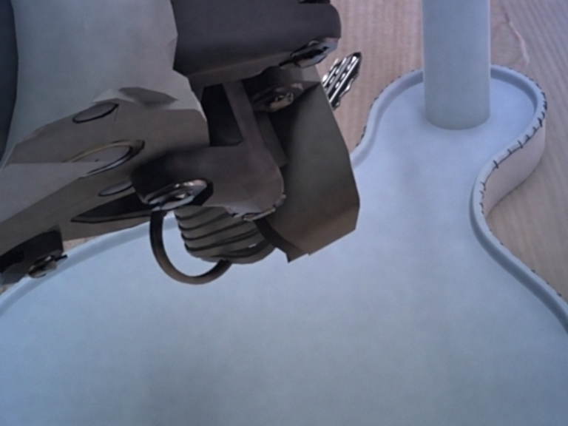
point (511, 319) distance to camera: 45.3 centimetres.
point (12, 2) → point (212, 413) length: 24.5 centimetres.
camera range to point (212, 413): 43.1 centimetres.
point (220, 362) distance to camera: 44.7 centimetres.
more remote of point (504, 368) and point (12, 2): Point (504, 368).
point (179, 419) camera distance: 42.9 centimetres.
viewer distance to point (487, 63): 52.6 centimetres.
